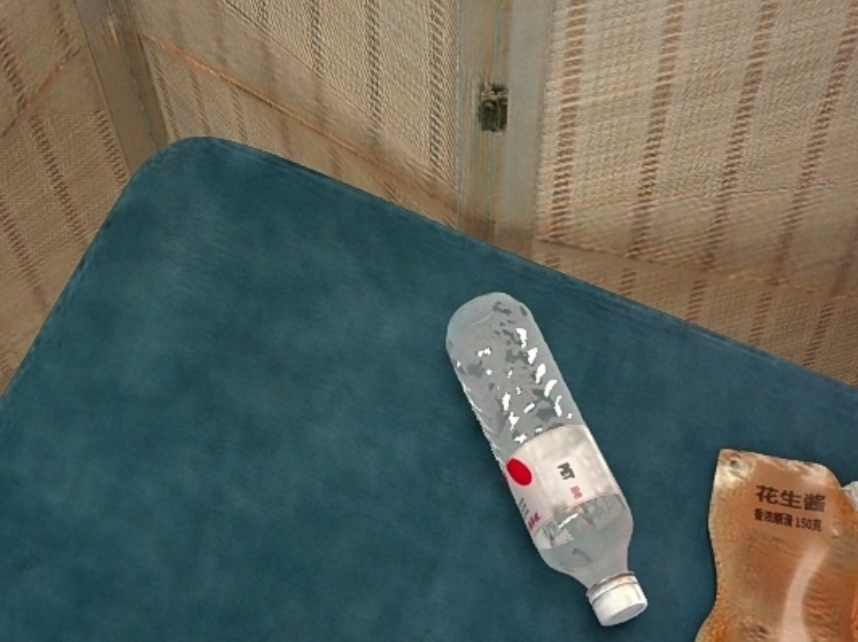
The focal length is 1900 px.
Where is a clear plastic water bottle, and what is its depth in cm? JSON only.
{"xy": [514, 395], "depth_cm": 119.2}
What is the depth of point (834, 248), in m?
1.516
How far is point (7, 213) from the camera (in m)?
1.840
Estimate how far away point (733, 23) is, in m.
1.207
